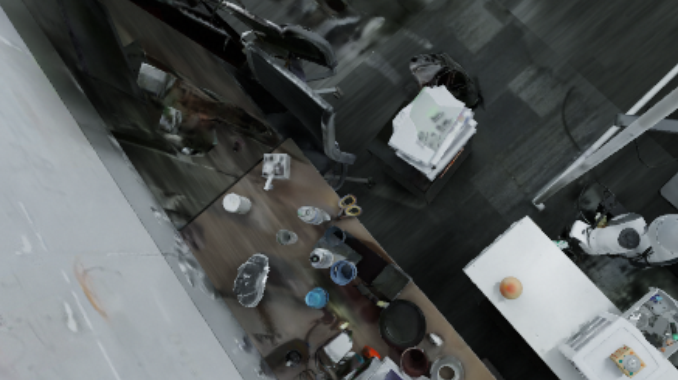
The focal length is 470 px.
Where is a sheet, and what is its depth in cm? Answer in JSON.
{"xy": [436, 126], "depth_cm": 192.2}
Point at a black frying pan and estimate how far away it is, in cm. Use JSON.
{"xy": [397, 326], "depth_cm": 171.2}
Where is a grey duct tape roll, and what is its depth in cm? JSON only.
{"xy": [450, 362], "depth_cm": 161.4}
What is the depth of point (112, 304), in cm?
131.1
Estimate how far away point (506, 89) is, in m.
2.60
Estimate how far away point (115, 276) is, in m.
1.41
